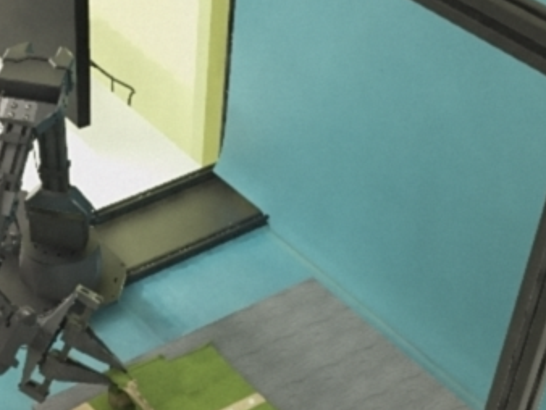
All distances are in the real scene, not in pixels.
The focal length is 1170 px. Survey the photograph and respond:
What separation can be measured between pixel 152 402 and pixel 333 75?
24.23 inches

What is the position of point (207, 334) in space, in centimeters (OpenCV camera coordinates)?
(-9.5, 18.9, 168.4)

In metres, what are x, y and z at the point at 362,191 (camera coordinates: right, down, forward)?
(0.143, -0.021, 1.882)

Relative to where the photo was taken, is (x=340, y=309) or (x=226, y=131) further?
(x=226, y=131)

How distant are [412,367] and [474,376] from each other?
0.164 metres

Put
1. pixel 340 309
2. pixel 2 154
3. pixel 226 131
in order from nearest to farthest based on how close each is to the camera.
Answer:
pixel 2 154, pixel 340 309, pixel 226 131

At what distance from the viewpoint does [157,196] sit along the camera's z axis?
2.120 metres

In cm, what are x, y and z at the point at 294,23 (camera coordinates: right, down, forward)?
(3.4, -28.9, 188.3)

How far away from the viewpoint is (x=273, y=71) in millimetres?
1969

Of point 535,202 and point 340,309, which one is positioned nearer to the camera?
point 535,202

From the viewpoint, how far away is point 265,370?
5.365 ft

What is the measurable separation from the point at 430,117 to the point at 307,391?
0.434 metres

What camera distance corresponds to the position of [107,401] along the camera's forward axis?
1.547 m

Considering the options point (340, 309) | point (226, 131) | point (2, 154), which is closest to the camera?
point (2, 154)

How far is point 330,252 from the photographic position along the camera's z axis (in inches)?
78.13

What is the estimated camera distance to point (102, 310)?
1.864 m

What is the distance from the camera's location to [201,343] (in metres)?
1.669

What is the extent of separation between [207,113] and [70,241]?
2.902 ft

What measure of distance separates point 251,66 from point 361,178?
0.299 meters

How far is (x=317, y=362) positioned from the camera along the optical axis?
5.441 feet

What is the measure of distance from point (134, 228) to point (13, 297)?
11.68 inches

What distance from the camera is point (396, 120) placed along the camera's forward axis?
1.766m

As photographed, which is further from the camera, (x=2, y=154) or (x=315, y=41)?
(x=315, y=41)
